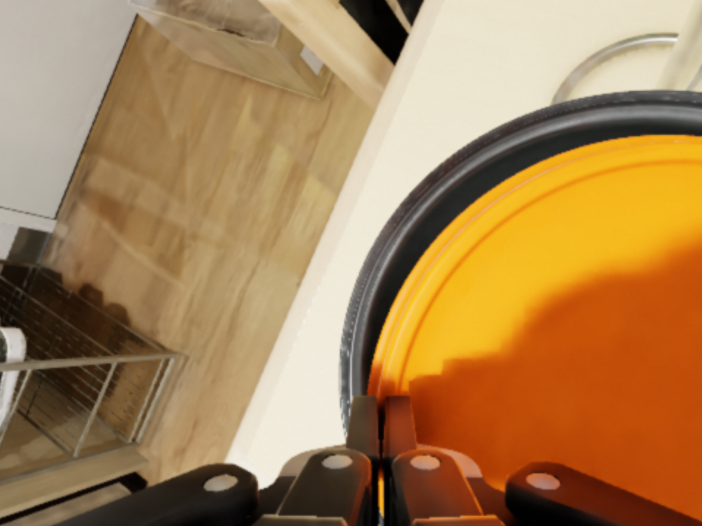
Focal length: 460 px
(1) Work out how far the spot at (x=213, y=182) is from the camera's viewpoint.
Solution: Its depth is about 1.47 metres.
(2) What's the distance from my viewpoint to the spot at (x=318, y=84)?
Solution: It's 1.31 metres away.
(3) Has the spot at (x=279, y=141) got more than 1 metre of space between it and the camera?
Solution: yes
